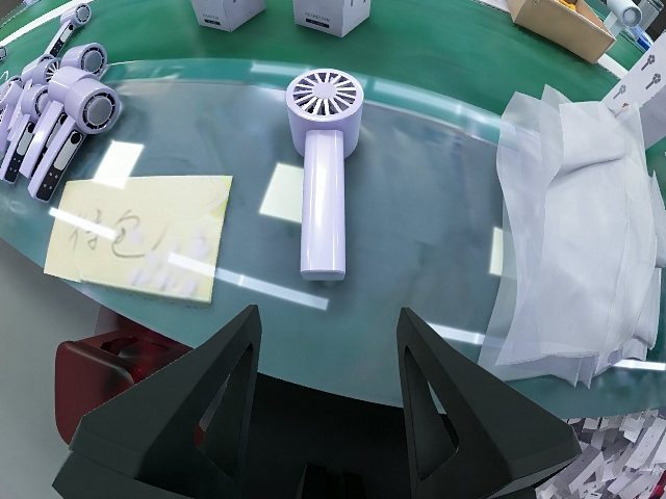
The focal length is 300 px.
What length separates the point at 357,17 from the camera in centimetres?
28.4

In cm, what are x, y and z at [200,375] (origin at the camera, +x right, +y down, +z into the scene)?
(-3.0, 2.9, 5.9)

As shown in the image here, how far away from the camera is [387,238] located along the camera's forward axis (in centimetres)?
22.4

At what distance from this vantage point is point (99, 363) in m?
0.457

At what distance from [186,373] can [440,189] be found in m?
0.231

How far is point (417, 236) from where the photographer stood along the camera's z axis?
0.225 metres

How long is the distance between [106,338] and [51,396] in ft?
2.762

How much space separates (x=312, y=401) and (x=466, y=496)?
0.687 metres

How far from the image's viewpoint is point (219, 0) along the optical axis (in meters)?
0.247

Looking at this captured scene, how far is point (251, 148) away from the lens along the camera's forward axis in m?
0.244

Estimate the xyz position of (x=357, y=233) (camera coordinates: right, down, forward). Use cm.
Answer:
(1.9, -1.2, 22.5)

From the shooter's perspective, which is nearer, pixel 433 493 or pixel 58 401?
pixel 433 493

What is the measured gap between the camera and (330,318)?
0.686 ft

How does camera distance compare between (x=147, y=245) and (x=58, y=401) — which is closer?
(x=147, y=245)

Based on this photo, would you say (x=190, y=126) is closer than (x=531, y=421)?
No

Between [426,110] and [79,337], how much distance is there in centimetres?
141.8

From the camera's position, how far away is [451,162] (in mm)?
243
